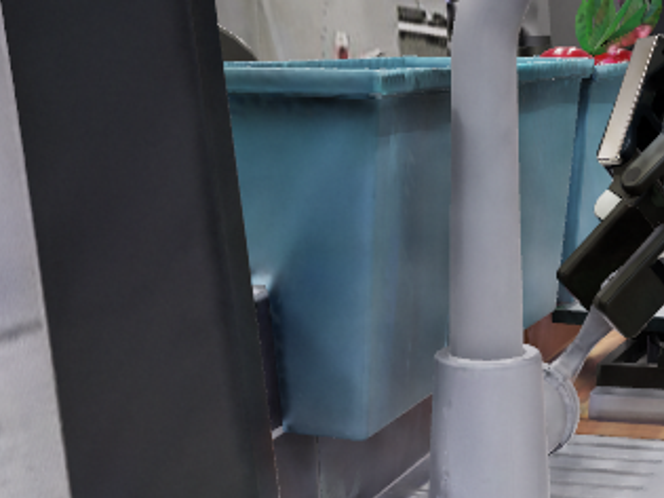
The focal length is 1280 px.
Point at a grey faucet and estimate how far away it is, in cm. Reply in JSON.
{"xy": [485, 85], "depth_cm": 39.5}
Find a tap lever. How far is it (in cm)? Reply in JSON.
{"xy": [559, 378], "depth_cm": 45.3}
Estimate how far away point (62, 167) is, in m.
0.256
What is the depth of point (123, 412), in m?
0.267
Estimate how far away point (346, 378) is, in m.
0.420
